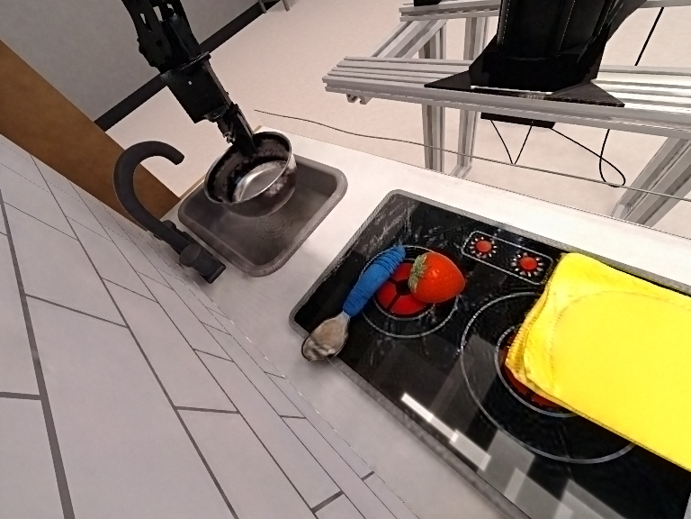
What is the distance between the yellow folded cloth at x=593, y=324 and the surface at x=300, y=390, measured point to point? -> about 0.222 metres
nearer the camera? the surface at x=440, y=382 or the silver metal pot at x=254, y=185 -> the surface at x=440, y=382
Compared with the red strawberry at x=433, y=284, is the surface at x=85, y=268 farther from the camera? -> no
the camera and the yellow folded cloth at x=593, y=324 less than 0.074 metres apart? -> no
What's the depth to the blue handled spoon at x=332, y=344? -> about 0.234 metres
